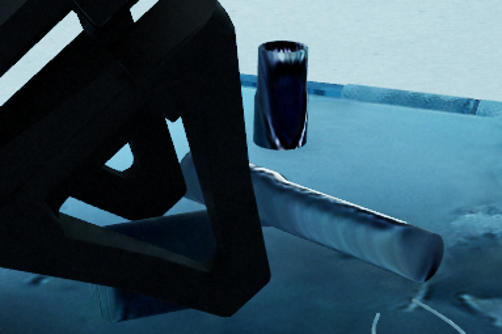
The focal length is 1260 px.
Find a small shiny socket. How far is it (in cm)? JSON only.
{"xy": [275, 117], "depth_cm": 41.1}
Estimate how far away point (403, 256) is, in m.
0.32
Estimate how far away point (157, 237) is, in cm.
30.3
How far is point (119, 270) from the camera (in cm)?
26.6
